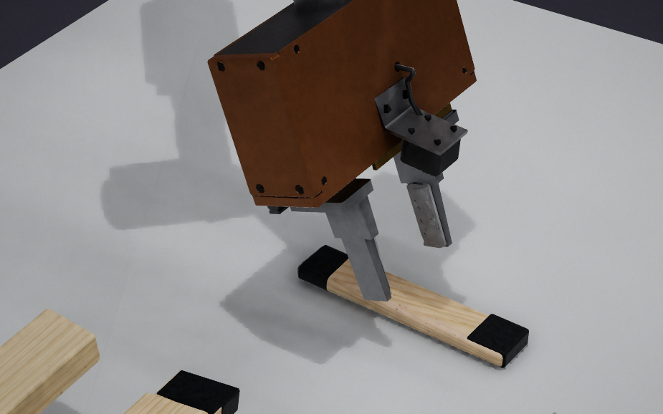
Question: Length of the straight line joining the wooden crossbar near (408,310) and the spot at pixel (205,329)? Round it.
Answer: 11 cm

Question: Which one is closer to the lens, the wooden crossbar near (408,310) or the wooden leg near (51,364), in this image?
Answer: the wooden leg

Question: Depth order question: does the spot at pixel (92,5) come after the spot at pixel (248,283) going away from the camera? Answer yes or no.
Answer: yes

